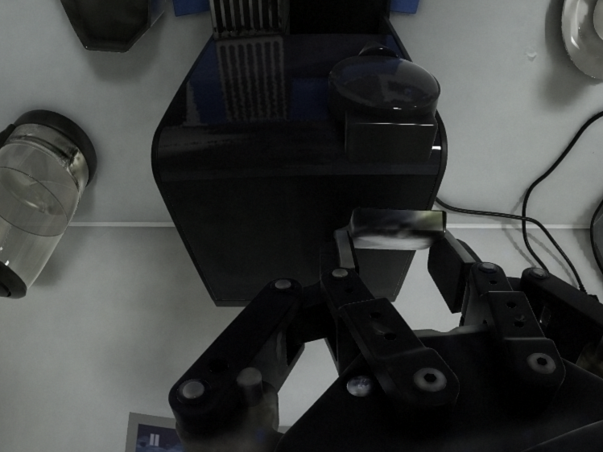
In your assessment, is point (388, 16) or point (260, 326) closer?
point (260, 326)

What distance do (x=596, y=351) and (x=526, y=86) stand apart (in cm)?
43.4

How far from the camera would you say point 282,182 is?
0.658ft

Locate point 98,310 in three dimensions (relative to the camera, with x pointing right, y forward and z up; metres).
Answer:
(-0.331, 0.521, -0.137)

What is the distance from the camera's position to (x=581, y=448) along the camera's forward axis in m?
0.026

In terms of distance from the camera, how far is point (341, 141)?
0.188 metres

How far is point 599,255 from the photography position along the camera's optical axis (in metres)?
0.577

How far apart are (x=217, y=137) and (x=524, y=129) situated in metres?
0.454

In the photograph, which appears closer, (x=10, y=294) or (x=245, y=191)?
(x=245, y=191)

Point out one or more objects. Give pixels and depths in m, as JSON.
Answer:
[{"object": "glass kettle", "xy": [2, 241], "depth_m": 0.324}]

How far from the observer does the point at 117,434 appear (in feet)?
1.329

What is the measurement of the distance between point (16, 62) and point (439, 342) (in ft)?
1.824

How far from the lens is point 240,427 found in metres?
0.070

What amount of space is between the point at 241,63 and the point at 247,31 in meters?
0.057

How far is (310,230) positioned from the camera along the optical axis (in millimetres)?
238

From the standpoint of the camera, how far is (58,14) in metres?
0.313

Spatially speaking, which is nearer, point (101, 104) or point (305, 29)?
point (305, 29)

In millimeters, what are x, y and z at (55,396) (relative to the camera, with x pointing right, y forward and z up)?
(-379, 429, -258)
